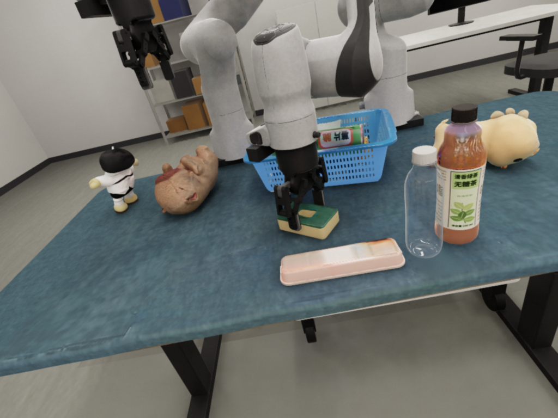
[request] Is the pink case located at (305, 262) in excess of 100 cm from the lens?
[reply] Nope.
[request] Quick one: depth of the brown plush toy located at (194, 179)? A rough figure will do. Reply in plain English.
[reply] Its depth is about 78 cm.
[request] Is the blue basket located at (384, 132) nearer the camera than the pale yellow animal toy located at (503, 143), or is it the reverse? Reply in plain English.
[reply] Going with the pale yellow animal toy.
[request] Can you tell how much farther the camera is from the spot at (323, 415) than from the spot at (328, 157)? A rough figure will do. Reply in plain English.
[reply] Just about 32 cm.
[request] How much depth separates the clear plastic bottle located at (431, 191) from the spot at (376, 330)? A rough figure will do. Reply in plain English.
[reply] Just about 82 cm.
